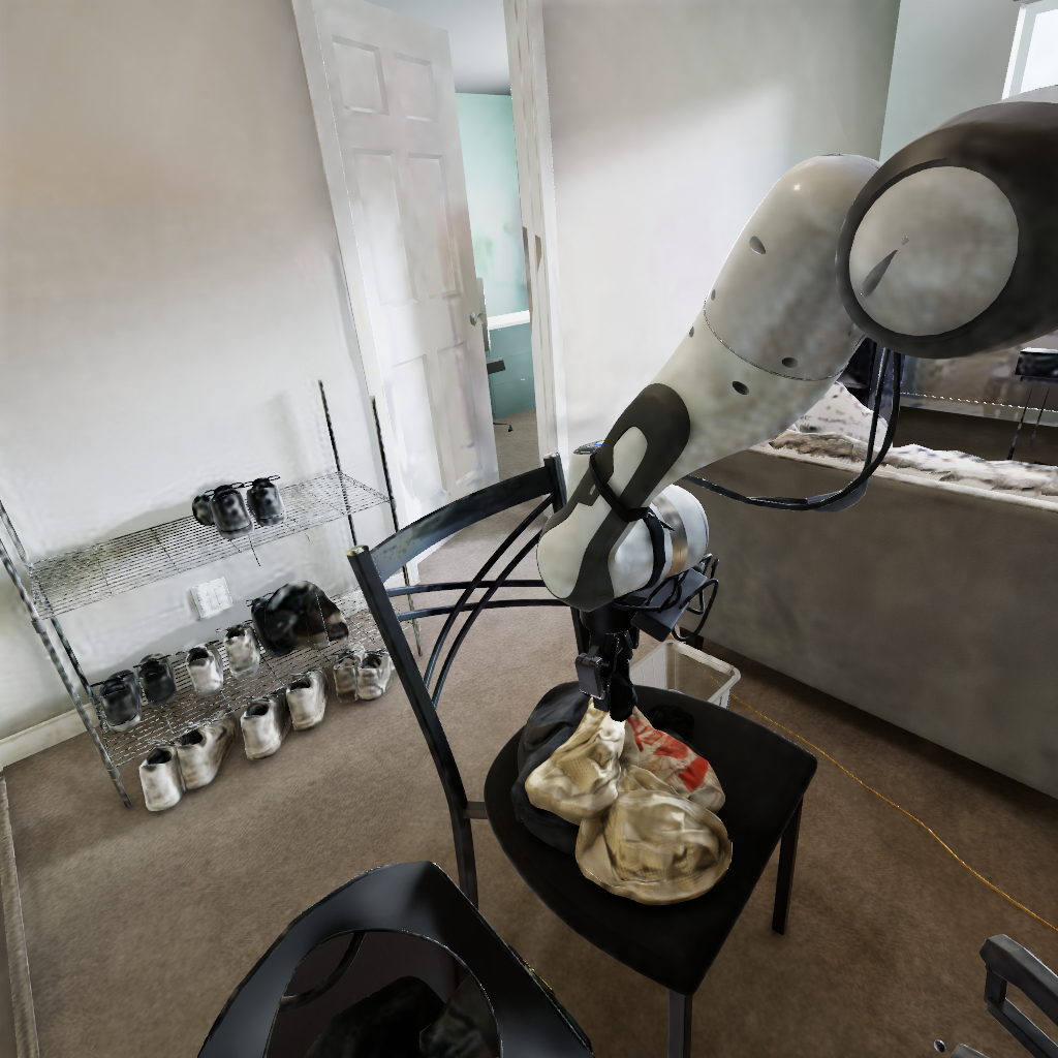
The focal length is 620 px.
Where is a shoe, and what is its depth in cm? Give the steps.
Pixel: (209, 744)
Endpoints: (199, 727), (219, 769)
Size in pixels = √((219 − 199)² + (769 − 727)²) = 47 px
Actual size ≈ 13.1 cm
Depth = focal length × actual size ÷ size in pixels = 620 × 13.1 ÷ 47 = 172.8 cm
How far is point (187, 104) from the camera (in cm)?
166.7
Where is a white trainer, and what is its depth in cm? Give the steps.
Pixel: (209, 656)
Endpoints: (196, 645), (214, 694)
Size in pixels = √((214 − 196)² + (694 − 645)²) = 52 px
Actual size ≈ 15.3 cm
Depth = focal length × actual size ÷ size in pixels = 620 × 15.3 ÷ 52 = 182.4 cm
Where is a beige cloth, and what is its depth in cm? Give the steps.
Pixel: (641, 799)
Endpoints: (585, 877), (689, 747)
Size in pixels = √((689 − 585)² + (877 − 747)²) = 166 px
Actual size ≈ 23.4 cm
Depth = focal length × actual size ÷ size in pixels = 620 × 23.4 ÷ 166 = 87.4 cm
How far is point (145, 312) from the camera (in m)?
1.741
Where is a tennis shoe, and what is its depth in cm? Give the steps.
Pixel: (304, 717)
Endpoints: (304, 677), (316, 728)
Size in pixels = √((316 − 304)² + (728 − 677)²) = 52 px
Actual size ≈ 15.3 cm
Depth = focal length × actual size ÷ size in pixels = 620 × 15.3 ÷ 52 = 182.4 cm
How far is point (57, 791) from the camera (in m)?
1.722
